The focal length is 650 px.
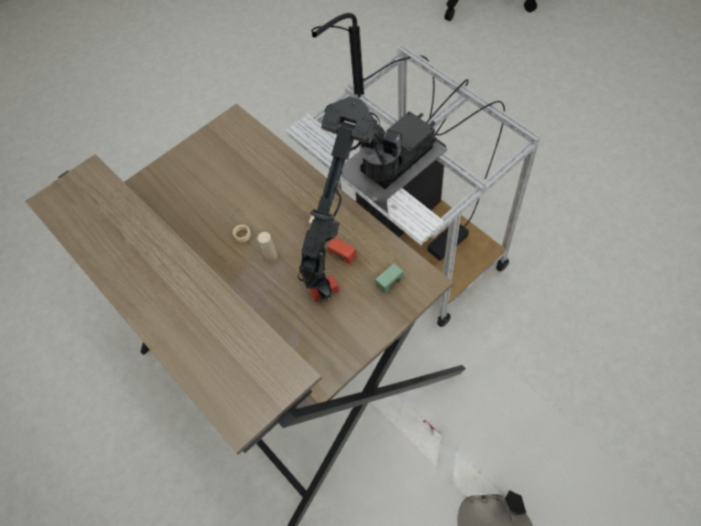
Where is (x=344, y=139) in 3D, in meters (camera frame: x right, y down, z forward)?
(-0.012, -0.241, 1.259)

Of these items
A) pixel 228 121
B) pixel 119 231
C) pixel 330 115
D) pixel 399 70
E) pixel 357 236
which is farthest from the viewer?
pixel 399 70

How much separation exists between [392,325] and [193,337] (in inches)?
16.78

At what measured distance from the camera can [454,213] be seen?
158.6 centimetres

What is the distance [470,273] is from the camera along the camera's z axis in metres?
2.088

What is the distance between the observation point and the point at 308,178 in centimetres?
163.6

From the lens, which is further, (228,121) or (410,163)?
(228,121)

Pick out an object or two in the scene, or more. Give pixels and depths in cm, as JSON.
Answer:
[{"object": "wooden cylinder", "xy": [268, 242], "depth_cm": 144.8}, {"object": "red arch", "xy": [332, 247], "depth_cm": 149.3}, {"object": "green arch", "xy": [385, 279], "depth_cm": 144.2}]

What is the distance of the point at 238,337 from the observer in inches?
50.52

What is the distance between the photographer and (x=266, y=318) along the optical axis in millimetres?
1449

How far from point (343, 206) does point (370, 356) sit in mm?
397

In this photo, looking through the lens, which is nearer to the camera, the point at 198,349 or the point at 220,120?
the point at 198,349

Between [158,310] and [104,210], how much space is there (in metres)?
0.302

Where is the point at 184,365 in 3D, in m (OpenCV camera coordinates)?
(-0.324, 0.201, 1.261)

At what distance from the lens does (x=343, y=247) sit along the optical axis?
58.67 inches

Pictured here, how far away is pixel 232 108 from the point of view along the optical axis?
1775 mm

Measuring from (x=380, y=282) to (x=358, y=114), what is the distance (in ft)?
1.264

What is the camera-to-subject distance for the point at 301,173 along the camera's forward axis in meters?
1.646
